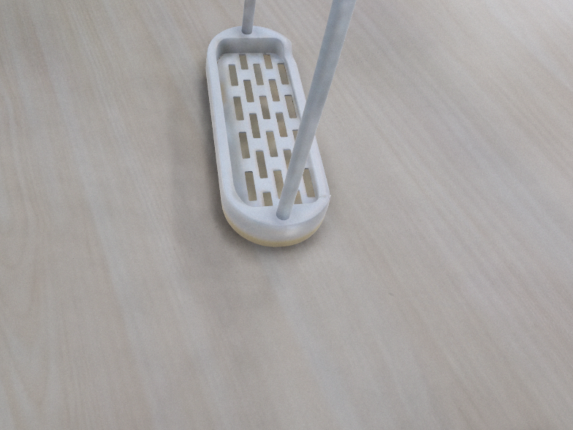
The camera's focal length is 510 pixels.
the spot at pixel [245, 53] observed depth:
0.371 m.
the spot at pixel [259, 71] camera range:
0.378 m.
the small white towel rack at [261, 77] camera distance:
0.375 m.
